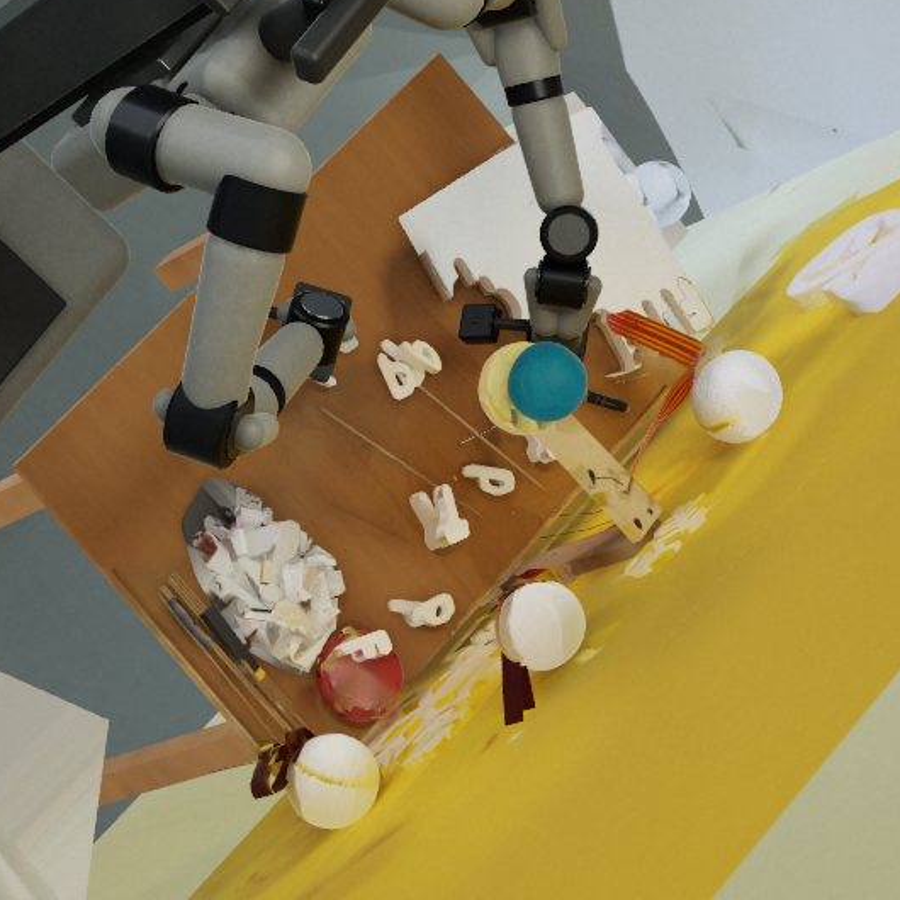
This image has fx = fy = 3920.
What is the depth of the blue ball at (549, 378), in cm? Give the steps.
Real size ≈ 8.3 cm
Edge pixels: (529, 418), (565, 347)
Size in the image = √((565 − 529)² + (418 − 347)²) = 80 px
Distance from the camera = focal length × real size / size in the image = 3920 × 8.3 / 80 = 406.7 cm
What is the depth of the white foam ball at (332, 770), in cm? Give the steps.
Real size ≈ 9.9 cm
Edge pixels: (332, 733), (332, 828)
Size in the image = 828 − 733 = 95 px
Distance from the camera = focal length × real size / size in the image = 3920 × 9.9 / 95 = 408.5 cm
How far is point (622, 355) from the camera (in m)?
4.618
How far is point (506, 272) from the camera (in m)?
4.547
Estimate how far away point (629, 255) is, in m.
4.634
